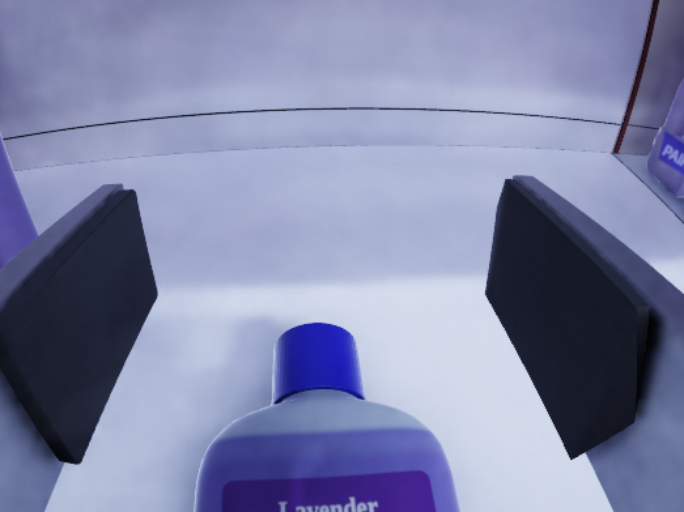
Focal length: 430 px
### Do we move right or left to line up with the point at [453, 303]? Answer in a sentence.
Relative to the gripper, the point at [453, 303] is on the right.

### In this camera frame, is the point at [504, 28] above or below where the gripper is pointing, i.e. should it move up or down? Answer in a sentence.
To point straight at the point at [504, 28], the robot's hand shifts in its camera picture up.

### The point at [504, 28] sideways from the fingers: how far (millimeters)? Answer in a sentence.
The lateral move that lines the hand up with the point at [504, 28] is 172 millimetres right.

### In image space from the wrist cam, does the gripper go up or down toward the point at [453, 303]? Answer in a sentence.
For the jaws to point directly at the point at [453, 303], the camera frame direction is down.

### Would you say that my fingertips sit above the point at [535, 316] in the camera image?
Yes.

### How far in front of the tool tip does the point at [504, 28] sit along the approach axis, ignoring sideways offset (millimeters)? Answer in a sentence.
To be level with the point at [504, 28], the gripper must still advance 319 millimetres.

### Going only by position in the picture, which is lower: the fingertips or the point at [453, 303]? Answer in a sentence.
In the picture, the point at [453, 303] appears lower than the fingertips.

